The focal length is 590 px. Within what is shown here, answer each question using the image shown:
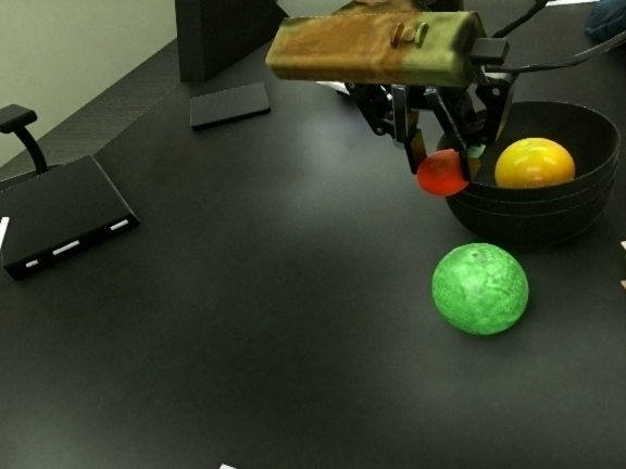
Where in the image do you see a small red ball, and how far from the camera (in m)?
(435, 180), 0.506 m

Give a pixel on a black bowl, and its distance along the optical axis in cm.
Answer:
(539, 236), 55.6 cm

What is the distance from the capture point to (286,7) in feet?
4.95

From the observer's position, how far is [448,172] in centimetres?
50.1

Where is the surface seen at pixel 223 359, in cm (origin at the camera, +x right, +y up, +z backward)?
(-8.8, -12.3, -57.3)

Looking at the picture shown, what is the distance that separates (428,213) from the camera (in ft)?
2.25

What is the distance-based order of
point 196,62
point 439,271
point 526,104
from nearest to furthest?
point 439,271 < point 526,104 < point 196,62

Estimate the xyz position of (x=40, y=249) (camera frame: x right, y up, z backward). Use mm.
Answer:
(-361, -19, -771)

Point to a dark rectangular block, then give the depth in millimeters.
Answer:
[217,114], 1026 millimeters

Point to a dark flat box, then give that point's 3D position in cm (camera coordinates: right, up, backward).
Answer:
(72,211), at (-34.7, 3.4, -83.9)

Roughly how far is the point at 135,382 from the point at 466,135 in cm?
38.8

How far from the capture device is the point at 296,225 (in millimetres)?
726

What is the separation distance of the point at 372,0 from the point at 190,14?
34.75 inches

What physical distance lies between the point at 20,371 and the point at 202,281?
21.5 cm

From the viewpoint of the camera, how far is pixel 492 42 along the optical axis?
319 mm

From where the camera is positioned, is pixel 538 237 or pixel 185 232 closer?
pixel 538 237

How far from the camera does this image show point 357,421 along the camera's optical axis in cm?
48.4

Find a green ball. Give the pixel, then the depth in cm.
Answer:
[492, 276], 48.8 cm

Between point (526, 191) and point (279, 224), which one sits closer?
point (526, 191)

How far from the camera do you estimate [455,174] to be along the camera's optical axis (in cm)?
50.2

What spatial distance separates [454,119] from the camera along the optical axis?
1.495ft

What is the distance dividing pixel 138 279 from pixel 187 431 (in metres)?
0.25
